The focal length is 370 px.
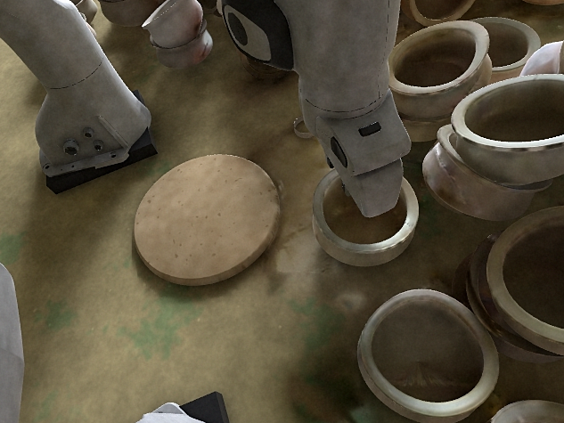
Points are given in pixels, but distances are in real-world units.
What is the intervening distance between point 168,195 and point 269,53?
330 millimetres

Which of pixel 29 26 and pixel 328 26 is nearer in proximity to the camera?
pixel 328 26

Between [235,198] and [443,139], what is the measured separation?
0.30 meters

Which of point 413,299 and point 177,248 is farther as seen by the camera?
point 177,248

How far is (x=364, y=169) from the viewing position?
1.207ft

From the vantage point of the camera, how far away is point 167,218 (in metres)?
0.58

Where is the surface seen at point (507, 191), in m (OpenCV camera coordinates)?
(0.230, -0.020, 0.398)

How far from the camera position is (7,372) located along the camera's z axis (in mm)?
143

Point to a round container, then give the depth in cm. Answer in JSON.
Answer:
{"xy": [402, 358], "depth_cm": 43.6}

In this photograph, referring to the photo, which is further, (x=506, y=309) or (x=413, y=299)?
(x=413, y=299)

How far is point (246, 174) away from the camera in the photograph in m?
0.61

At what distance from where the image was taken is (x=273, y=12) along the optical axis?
321 millimetres

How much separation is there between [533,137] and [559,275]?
0.525ft

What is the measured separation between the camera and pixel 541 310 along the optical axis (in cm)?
39.3

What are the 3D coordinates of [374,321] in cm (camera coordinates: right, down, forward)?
(9.9, 12.0, 40.7)

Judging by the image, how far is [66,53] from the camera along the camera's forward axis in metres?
0.53

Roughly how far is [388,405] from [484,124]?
345mm

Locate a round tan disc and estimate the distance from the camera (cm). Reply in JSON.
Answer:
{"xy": [200, 244], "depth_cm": 54.3}

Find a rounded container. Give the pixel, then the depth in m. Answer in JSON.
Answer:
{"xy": [185, 54], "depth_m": 0.762}

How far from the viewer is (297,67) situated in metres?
0.36
